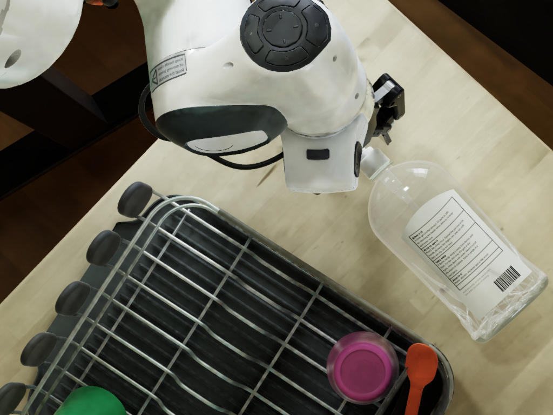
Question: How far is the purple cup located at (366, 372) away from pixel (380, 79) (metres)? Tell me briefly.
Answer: Estimated: 0.287 m.

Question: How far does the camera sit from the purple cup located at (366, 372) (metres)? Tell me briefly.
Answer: Approximately 1.131 m.

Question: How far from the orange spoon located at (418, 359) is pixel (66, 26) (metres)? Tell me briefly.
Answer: The distance is about 0.487 m.

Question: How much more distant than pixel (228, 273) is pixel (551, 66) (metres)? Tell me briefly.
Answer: Something like 0.878 m.

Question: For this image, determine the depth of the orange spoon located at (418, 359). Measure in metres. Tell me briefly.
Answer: 1.104 m or so.

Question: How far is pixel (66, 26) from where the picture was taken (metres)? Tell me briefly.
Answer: About 0.810 m from the camera.

